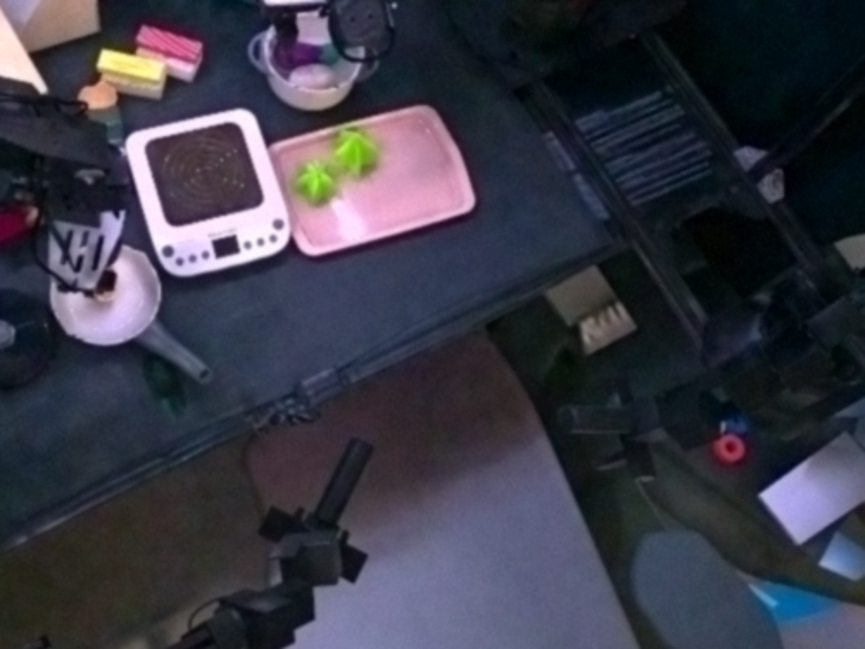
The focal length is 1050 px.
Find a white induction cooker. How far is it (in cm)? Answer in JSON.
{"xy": [197, 163], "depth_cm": 117.7}
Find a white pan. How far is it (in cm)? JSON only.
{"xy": [87, 313], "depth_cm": 113.7}
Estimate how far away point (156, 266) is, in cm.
116.7
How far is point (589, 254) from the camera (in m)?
1.215
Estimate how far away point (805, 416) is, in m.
1.136
